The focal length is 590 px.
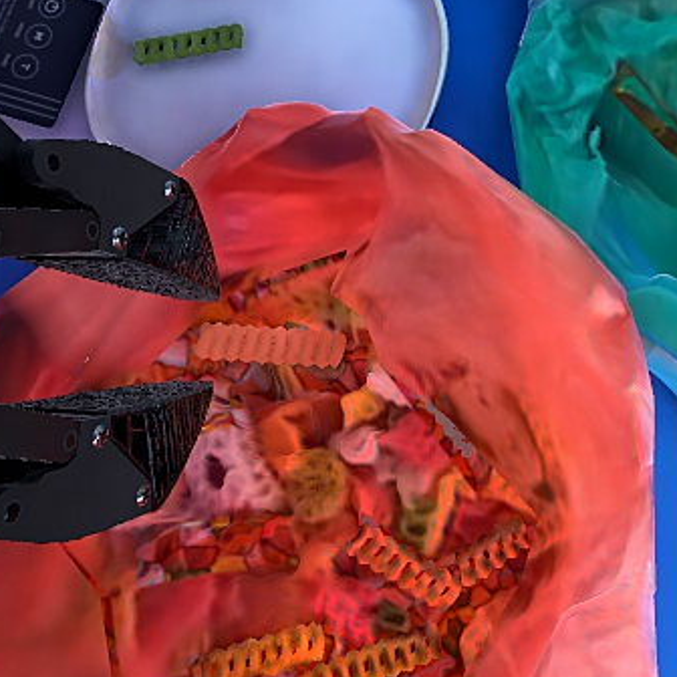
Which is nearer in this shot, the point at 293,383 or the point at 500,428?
the point at 500,428

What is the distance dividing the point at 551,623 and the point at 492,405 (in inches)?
3.41

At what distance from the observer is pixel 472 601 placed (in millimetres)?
252

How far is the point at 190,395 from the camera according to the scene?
0.568 ft

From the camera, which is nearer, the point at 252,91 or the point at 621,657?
the point at 621,657

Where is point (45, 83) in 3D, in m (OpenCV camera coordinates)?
(-0.138, -0.122, 0.282)

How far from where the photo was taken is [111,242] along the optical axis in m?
0.129

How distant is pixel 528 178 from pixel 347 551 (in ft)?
0.561

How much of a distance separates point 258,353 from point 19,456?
0.133 metres

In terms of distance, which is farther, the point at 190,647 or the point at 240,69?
the point at 240,69

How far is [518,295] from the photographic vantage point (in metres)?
0.168

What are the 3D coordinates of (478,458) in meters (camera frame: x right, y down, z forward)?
(0.060, 0.049, 0.254)

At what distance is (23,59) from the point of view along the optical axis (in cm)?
28.3

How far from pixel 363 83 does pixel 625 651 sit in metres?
0.235

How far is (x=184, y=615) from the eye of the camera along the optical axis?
0.790 feet

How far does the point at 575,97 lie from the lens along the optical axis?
25.4 cm

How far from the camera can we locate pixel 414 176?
7.85 inches
